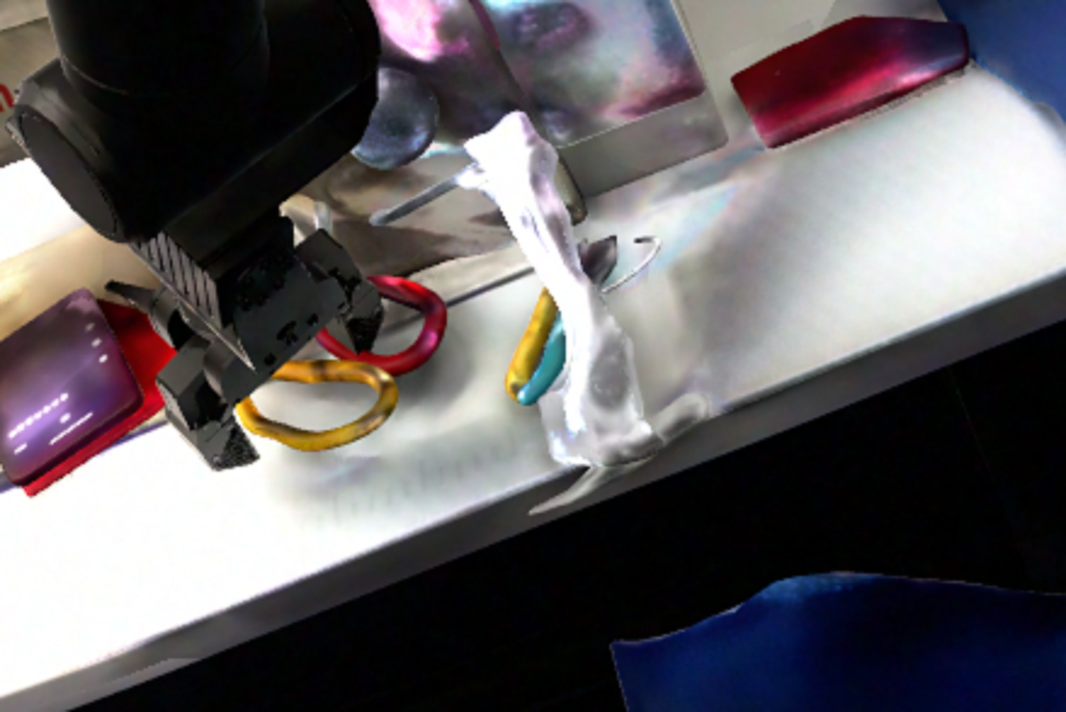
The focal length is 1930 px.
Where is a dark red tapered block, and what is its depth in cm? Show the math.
Location: (787, 86)
Endpoints: (748, 116), (949, 22)
Span in pixels = sqrt((949 - 748)^2 + (116 - 22)^2) = 222 px
Actual span ≈ 12.2 cm
Distance from the camera = focal length * actual span / span in pixels = 1930 * 12.2 / 222 = 106.1 cm
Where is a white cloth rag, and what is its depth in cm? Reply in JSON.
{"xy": [579, 404], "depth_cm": 95.9}
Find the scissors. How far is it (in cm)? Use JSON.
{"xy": [411, 295], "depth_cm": 104.8}
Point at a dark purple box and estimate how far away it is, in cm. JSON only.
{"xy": [42, 390], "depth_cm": 114.2}
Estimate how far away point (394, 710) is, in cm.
162.0
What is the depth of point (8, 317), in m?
1.222
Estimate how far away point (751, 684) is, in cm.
99.0
